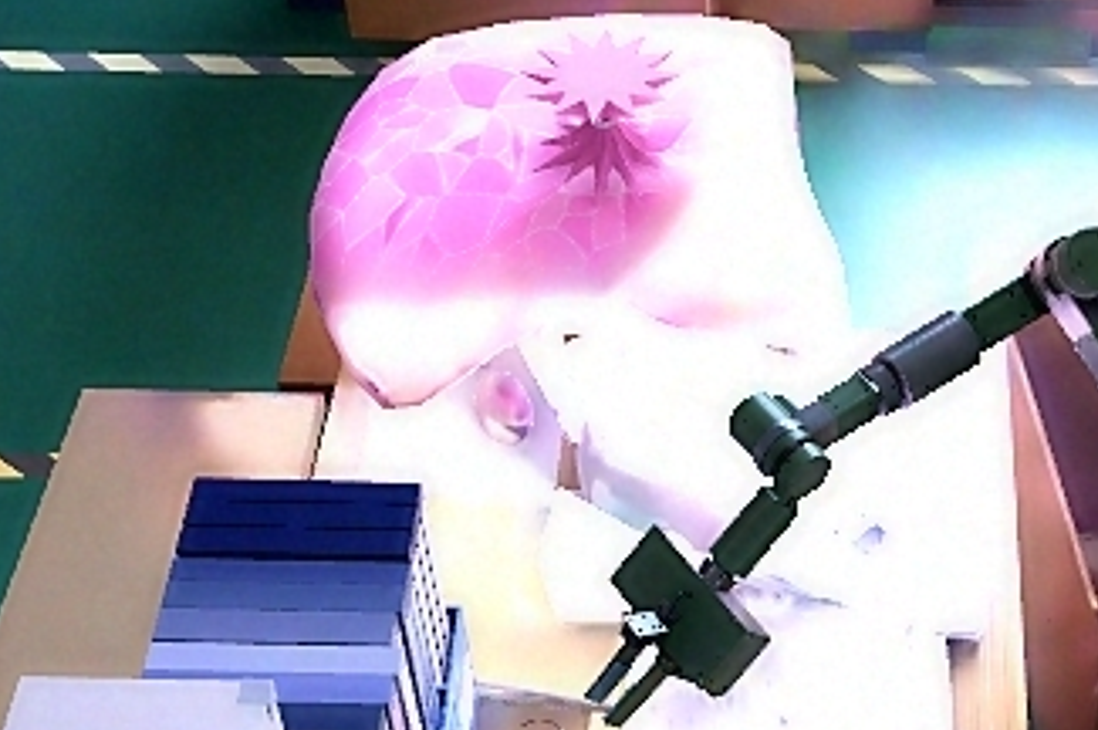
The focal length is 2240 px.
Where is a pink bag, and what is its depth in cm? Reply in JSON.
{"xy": [545, 231], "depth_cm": 248.8}
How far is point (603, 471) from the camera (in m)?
2.310
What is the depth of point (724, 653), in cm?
199.9
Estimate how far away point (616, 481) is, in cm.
229.8
